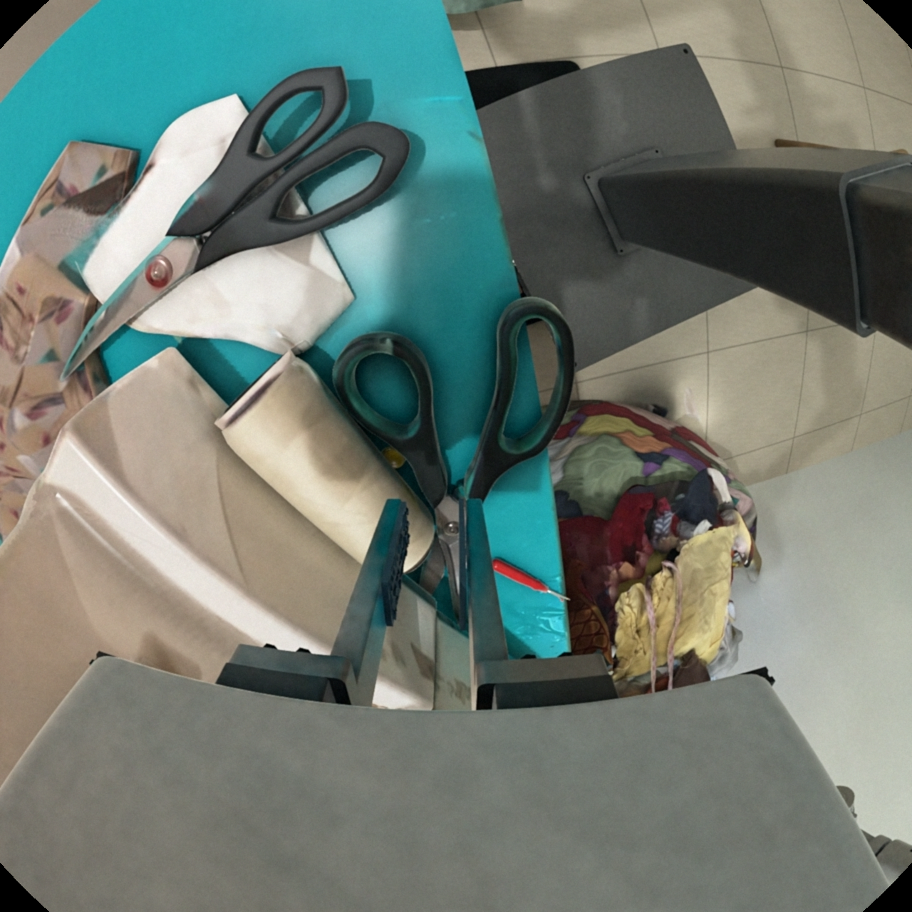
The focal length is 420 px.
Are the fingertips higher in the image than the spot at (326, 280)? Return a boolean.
false
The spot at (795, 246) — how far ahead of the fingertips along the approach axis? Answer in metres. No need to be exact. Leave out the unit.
0.15
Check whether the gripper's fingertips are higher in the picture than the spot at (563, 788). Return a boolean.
true
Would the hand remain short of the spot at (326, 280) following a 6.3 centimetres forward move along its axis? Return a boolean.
false
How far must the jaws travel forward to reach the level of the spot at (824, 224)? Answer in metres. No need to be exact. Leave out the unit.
0.10
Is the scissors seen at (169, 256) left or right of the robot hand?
left
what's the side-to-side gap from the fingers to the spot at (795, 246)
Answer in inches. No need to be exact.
right 12
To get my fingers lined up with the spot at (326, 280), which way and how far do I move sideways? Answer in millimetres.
left 50
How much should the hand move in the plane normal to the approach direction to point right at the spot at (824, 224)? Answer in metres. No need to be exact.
right 0.29, then up 0.18
